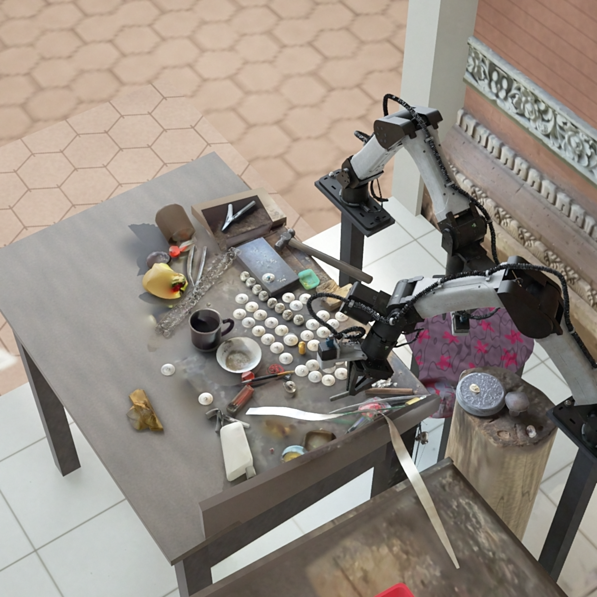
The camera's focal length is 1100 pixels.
Input: Which of the long silver strip at x=406, y=467 or the ball peen hammer at x=284, y=237 is the shorter distance from the camera?
Output: The long silver strip
Input: The grey steel slab at x=262, y=255 from the long silver strip at x=406, y=467, distance?
Output: 2.1 ft
Input: Camera distance of the grey steel slab at x=262, y=255?
Output: 8.1 ft
Input: How much distance separates the camera from the white plastic bottle at x=237, y=461?
Output: 6.9 ft
Input: Say the depth of pixel x=523, y=433.
Output: 7.8 ft
Input: Give the depth of the round grey metal block at x=492, y=396 relative to the camera.
Output: 8.0 ft
Input: Find the distance between the ball peen hammer at x=284, y=237 and the white plastic bottle at x=237, y=461.
Output: 2.0 ft
Input: Which is at a greater distance from the camera, pixel x=495, y=481 or pixel x=431, y=300?
Output: Pixel x=495, y=481
